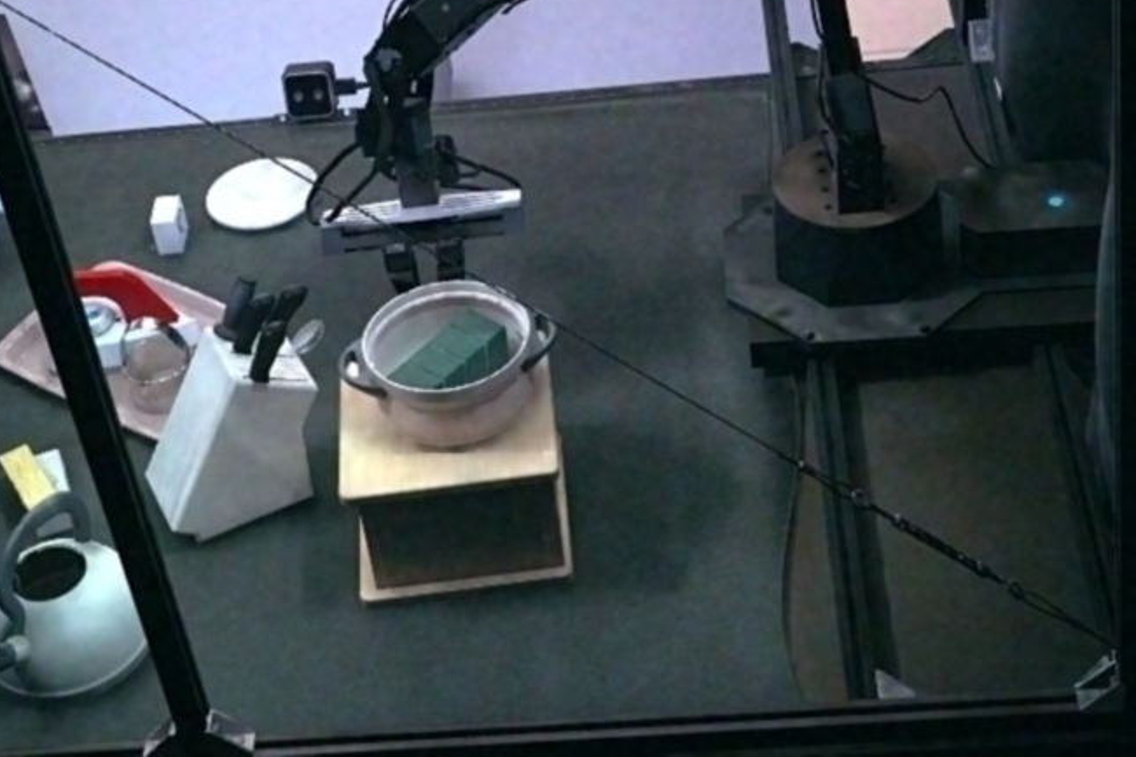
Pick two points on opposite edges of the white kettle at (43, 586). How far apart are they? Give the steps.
Physical span: about 13.6 cm
Opposite edges: (21, 519), (81, 700)
Apparent span = sqrt((81 - 21)^2 + (700 - 519)^2) = 191 px
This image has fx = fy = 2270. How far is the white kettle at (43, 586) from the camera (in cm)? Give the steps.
Depth = focal length * physical span / apparent span = 2270 * 13.6 / 191 = 161.6 cm
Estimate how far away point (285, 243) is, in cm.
193.7
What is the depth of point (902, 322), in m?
1.685
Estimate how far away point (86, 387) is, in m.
1.280
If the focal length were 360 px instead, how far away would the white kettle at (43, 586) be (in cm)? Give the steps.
Depth = focal length * physical span / apparent span = 360 * 13.6 / 191 = 25.6 cm
